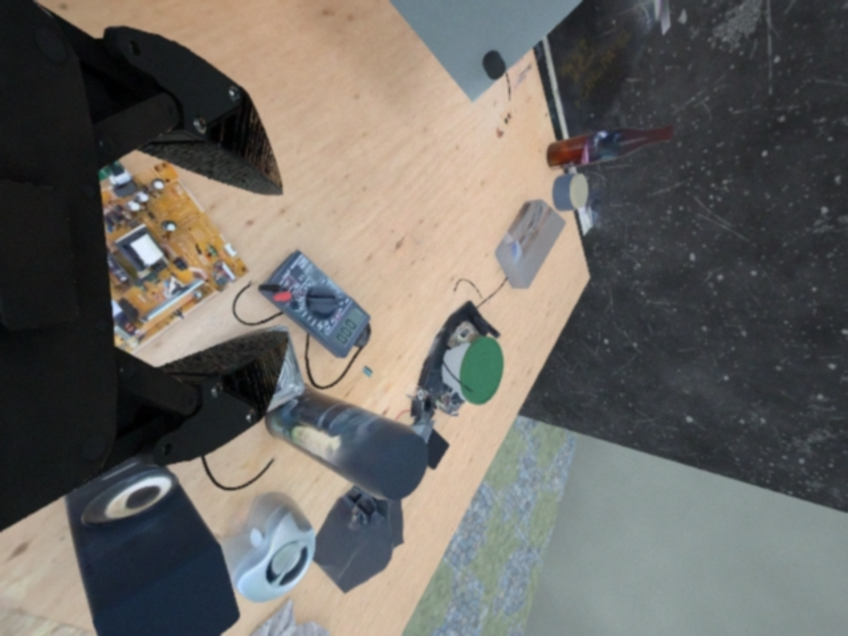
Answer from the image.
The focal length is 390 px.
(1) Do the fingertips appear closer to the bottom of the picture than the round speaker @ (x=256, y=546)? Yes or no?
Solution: No.
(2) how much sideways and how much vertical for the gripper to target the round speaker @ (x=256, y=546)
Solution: The offset is 4.7 inches to the left and 11.3 inches down.
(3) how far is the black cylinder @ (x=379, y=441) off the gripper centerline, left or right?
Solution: From here, 0.8 inches to the right.
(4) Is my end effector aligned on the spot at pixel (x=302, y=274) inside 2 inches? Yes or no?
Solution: No.
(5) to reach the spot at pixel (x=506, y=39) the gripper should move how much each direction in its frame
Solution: I'd say 5.3 inches to the right, 9.9 inches up and 11.4 inches forward.
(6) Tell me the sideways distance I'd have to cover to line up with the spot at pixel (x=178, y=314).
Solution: Looks like 7.4 inches to the left.
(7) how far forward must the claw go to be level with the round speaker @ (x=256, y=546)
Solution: The round speaker @ (x=256, y=546): 6.3 inches.
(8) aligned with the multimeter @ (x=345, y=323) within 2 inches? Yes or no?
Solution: No.
